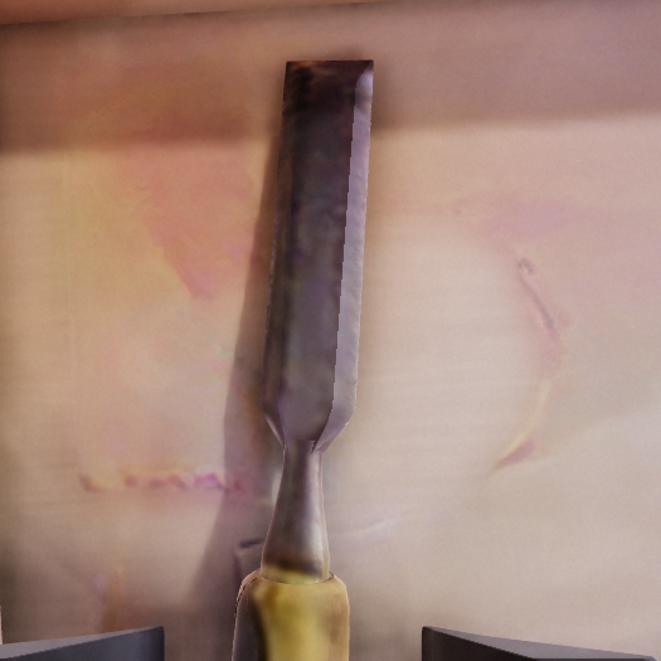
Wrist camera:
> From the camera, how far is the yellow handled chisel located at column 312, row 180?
6.0 inches
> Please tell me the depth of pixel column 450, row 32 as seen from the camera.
6.5 inches
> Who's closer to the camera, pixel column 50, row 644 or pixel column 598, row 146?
Pixel column 50, row 644
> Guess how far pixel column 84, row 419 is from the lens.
6.2 inches
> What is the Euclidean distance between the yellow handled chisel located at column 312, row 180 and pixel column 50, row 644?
4.4 inches
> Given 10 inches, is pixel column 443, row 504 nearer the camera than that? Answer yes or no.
Yes
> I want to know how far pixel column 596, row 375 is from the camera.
6.3 inches
